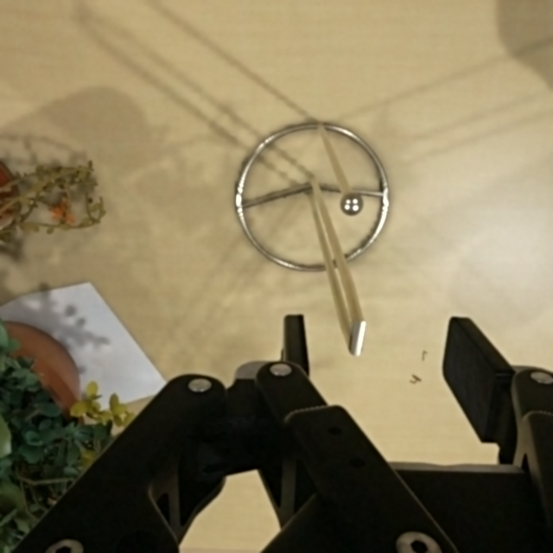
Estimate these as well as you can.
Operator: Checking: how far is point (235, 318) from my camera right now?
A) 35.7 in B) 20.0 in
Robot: B) 20.0 in
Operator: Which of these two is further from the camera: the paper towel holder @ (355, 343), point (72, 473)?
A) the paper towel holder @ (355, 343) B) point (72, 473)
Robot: B) point (72, 473)
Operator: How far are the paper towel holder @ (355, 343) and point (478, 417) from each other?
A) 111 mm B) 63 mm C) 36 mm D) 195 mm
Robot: B) 63 mm
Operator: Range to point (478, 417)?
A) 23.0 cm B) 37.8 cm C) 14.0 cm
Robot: C) 14.0 cm
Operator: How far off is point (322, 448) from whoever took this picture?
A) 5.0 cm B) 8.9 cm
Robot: B) 8.9 cm
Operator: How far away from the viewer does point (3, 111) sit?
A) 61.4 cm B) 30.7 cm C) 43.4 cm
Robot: C) 43.4 cm
